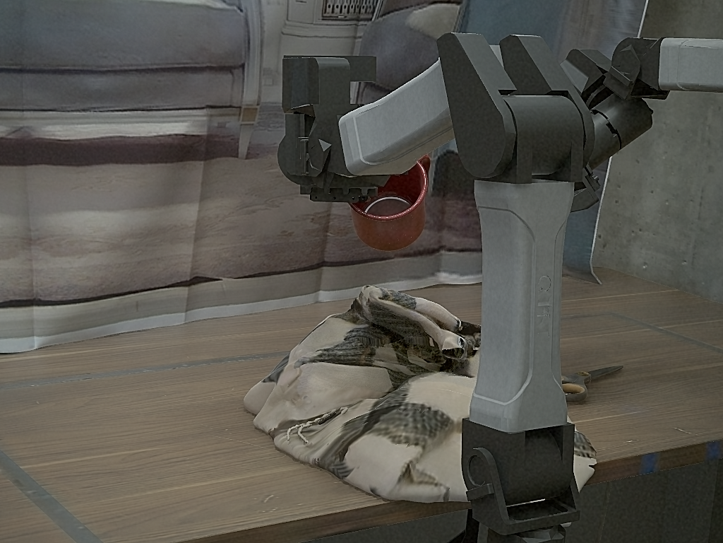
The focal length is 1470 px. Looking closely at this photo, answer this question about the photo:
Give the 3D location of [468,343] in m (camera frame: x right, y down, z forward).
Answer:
(0.112, 0.076, 1.536)

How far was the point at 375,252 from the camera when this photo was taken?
2167 millimetres

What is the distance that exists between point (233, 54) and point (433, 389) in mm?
632

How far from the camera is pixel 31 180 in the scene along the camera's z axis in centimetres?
180.9

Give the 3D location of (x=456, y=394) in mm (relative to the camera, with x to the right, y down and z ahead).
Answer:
(94, 121, 1449)

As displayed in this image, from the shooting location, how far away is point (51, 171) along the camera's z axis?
181.6 cm

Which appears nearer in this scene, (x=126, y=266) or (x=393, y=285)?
(x=126, y=266)

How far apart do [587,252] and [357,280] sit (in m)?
0.41

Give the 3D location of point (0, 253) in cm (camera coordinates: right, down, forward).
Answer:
(-43.7, -2.2, 178.0)

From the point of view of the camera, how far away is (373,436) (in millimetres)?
1423

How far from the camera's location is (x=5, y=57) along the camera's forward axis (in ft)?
5.87

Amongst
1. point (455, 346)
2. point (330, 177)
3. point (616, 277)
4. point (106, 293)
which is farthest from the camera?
point (616, 277)

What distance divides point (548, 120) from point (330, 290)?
1.04 metres

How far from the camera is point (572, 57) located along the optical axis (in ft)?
5.56

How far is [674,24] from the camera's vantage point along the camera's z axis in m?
2.38

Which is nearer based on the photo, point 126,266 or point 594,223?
point 126,266

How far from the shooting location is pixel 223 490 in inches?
54.68

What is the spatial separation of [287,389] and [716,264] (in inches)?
40.20

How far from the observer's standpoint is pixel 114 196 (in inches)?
72.18

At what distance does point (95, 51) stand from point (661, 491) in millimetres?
1210

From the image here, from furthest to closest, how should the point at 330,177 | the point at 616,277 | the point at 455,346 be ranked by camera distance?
the point at 616,277 > the point at 455,346 > the point at 330,177

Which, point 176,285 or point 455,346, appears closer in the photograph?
point 455,346

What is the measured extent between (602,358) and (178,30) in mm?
696
